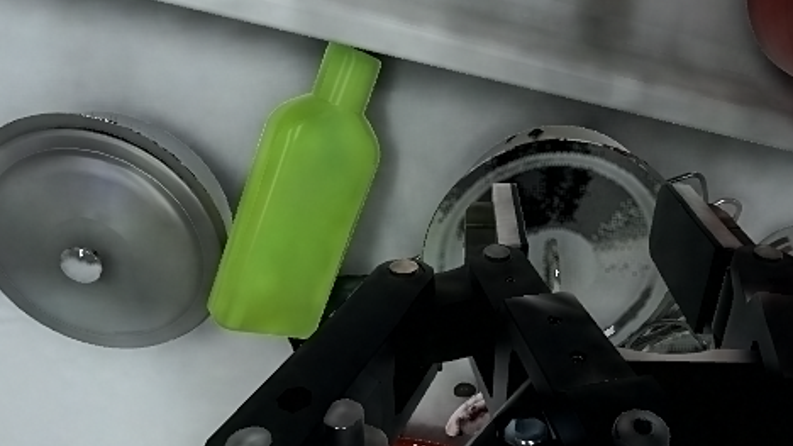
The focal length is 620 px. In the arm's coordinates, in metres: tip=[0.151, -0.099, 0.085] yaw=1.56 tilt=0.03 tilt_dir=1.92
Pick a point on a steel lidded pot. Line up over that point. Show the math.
Steel lidded pot: pixel (170, 155)
Going straight down, the gripper lands at: (551, 152)
Error right in the picture: about -0.137 m
Error up in the picture: about -0.005 m
Picture right, in the arm's axes = (cos(yaw), sin(yaw)) = (cos(1.56), sin(1.56)) = (0.011, 1.000)
Picture up, in the arm's axes = (-sin(yaw), cos(yaw)) = (-1.000, 0.011)
Move = error right * picture right + error up * picture up = -0.137 * (0.011, 1.000) + (-0.005) * (-1.000, 0.011) = (0.003, -0.137) m
Goal = tip + move = (0.151, -0.099) + (0.003, -0.137) = (0.154, -0.236) m
Length of the move = sqrt(0.003^2 + (-0.137)^2) = 0.137 m
Already lined up (within 0.02 m)? 0.137 >= 0.02, so no
